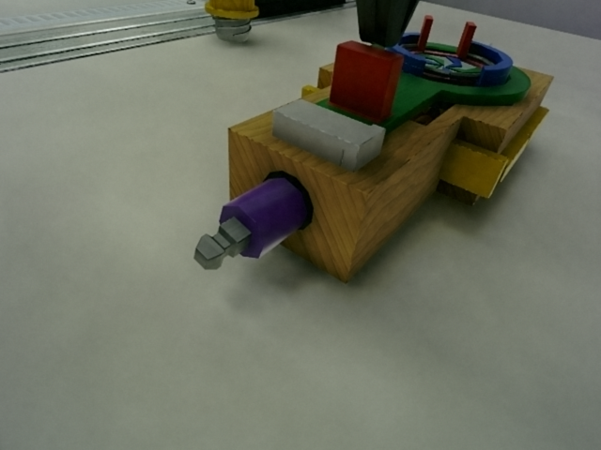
**Question:** Give me the direct distance from point <314, 212> to the spindle located at <270, 204>.
**Answer:** Somewhere around 0.017 m.

**Question:** What is the true 3D distance from the red block located at <376, 84> to the clip located at <468, 27>?
**Answer:** They're about 0.109 m apart.

**Question:** Need the farther of the red block located at <376, 84> and the clip located at <468, 27> from the camera.
**Answer:** Looks like the clip.

